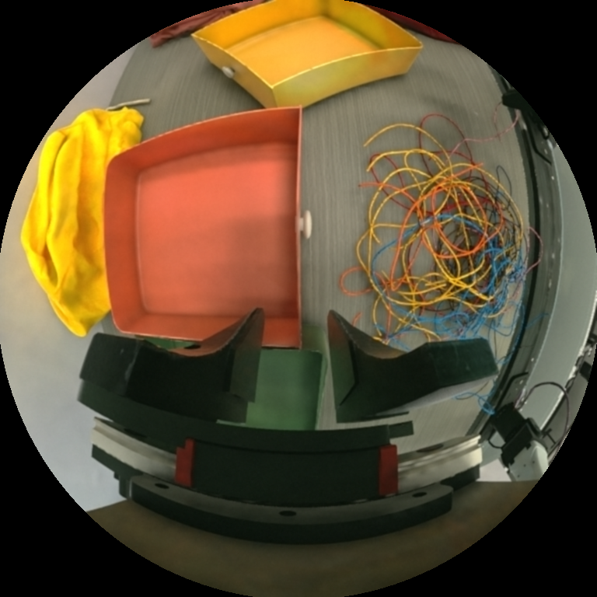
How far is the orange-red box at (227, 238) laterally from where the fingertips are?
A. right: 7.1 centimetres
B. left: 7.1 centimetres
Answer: B. left: 7.1 centimetres
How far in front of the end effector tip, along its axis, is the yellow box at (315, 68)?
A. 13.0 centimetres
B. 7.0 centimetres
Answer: A. 13.0 centimetres
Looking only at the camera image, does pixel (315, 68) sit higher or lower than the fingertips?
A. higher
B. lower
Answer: A. higher
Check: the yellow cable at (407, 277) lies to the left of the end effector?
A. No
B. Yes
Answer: A. No
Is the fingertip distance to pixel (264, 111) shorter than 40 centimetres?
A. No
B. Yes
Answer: B. Yes
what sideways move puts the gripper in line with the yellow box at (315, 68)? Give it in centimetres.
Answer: right: 1.4 centimetres
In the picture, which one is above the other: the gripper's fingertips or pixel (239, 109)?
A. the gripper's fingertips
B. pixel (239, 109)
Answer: B. pixel (239, 109)
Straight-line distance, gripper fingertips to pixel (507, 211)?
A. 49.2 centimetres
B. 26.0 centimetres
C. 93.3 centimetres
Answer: B. 26.0 centimetres
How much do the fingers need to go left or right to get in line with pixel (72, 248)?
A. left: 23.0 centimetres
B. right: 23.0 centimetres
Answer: A. left: 23.0 centimetres
